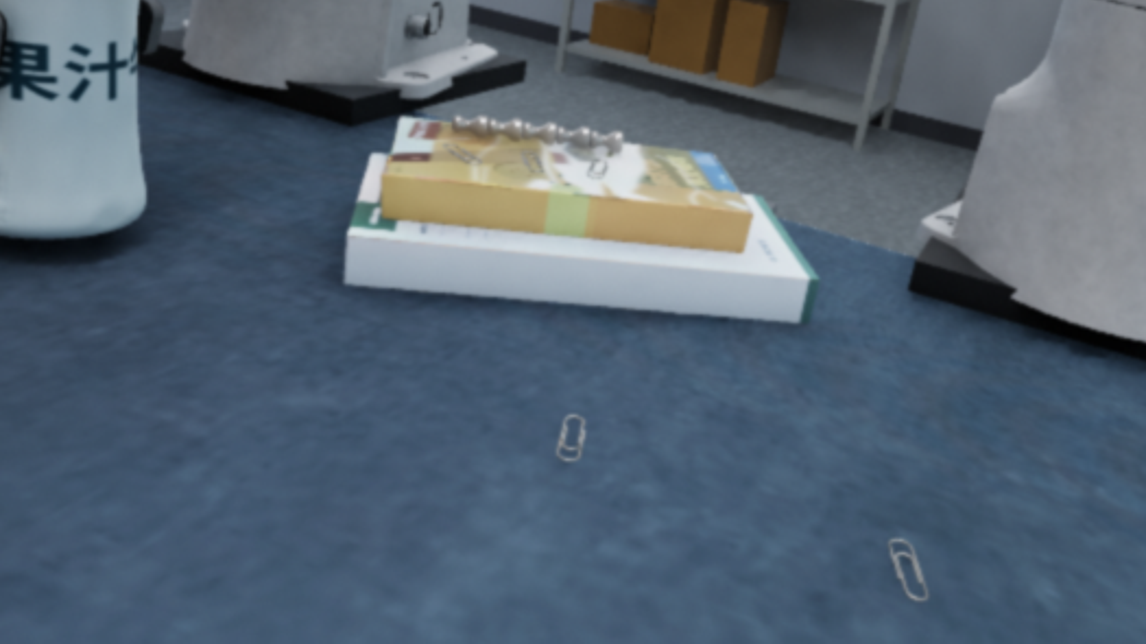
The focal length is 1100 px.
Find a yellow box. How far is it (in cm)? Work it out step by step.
Pixel: (557, 204)
Edge pixels: (384, 167), (746, 202)
Apparent size = √((746 − 384)² + (202 − 167)²) = 364 px
Actual size ≈ 15.6 cm
Distance from the camera = focal length × actual size / apparent size = 1100 × 15.6 / 364 = 47.1 cm
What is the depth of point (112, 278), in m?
0.412
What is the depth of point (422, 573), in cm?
28.5
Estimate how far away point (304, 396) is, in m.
0.357
